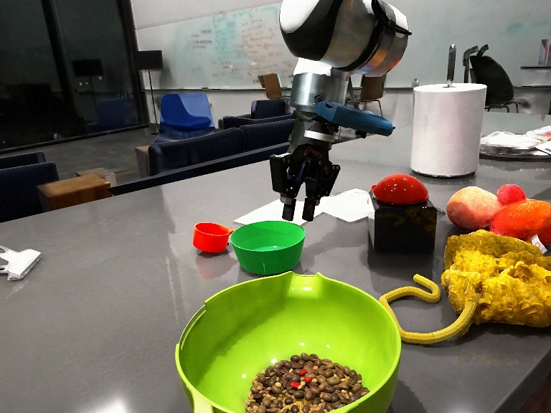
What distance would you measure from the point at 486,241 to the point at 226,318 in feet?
1.240

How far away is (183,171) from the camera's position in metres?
2.509

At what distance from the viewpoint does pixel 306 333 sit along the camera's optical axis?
43.4 centimetres

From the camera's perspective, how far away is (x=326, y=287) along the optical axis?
42.3 centimetres

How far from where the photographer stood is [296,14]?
0.480 m

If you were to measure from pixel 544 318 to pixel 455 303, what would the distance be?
0.298ft

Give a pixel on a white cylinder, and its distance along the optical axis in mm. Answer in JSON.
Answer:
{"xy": [448, 147], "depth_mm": 987}

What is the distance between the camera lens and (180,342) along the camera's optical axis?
0.343 metres

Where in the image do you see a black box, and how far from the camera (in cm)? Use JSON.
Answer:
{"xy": [411, 219], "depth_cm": 64.1}

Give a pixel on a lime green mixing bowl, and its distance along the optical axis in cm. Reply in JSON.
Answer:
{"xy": [311, 315], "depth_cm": 43.5}

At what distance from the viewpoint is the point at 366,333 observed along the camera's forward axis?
0.393m

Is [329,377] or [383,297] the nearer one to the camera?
[329,377]

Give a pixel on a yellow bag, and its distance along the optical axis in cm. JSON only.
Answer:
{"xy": [488, 259], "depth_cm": 50.6}

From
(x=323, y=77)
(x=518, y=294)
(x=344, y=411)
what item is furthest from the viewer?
(x=323, y=77)

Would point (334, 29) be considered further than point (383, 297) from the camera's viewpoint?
No

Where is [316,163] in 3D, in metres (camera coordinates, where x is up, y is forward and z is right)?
(0.069, 0.653, 0.065)

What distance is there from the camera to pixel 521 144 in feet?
3.905

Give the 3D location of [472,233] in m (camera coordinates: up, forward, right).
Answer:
(-0.039, 0.585, 0.284)

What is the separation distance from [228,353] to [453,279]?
28.3 cm

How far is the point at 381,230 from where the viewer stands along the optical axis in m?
0.653

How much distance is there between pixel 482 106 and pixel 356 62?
596mm
